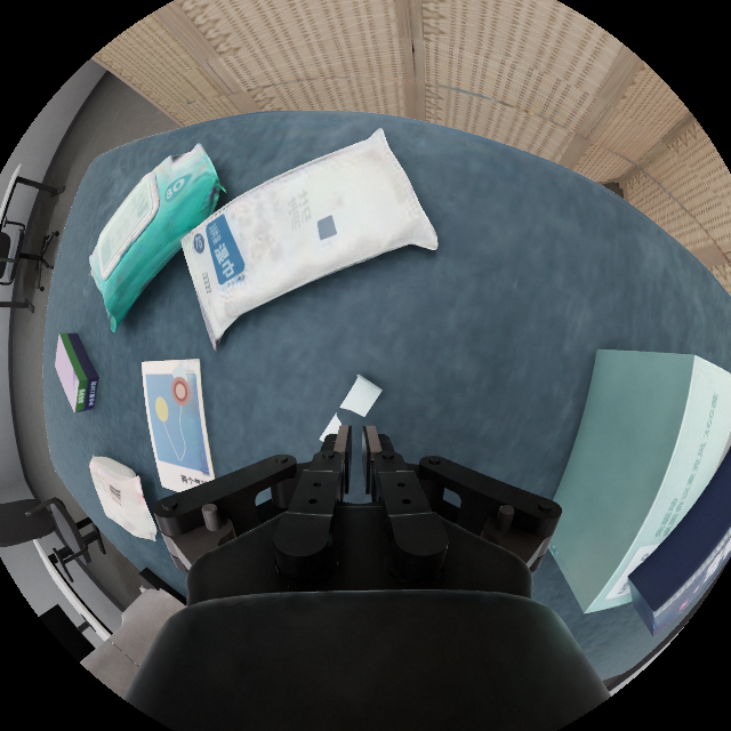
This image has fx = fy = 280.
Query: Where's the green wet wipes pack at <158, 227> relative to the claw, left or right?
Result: Left.
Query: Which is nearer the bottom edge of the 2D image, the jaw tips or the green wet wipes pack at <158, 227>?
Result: The jaw tips.
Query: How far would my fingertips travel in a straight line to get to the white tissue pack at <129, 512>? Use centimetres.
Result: About 33.1 centimeters.
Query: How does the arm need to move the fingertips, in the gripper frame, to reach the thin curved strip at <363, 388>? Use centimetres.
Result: Right by 0.5 centimeters / up by 2.0 centimeters / forward by 5.5 centimeters.
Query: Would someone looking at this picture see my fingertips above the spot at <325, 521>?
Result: Yes.
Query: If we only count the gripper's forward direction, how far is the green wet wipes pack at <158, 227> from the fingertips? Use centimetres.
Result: About 4.6 centimeters.
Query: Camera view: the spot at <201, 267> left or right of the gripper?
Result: Left.
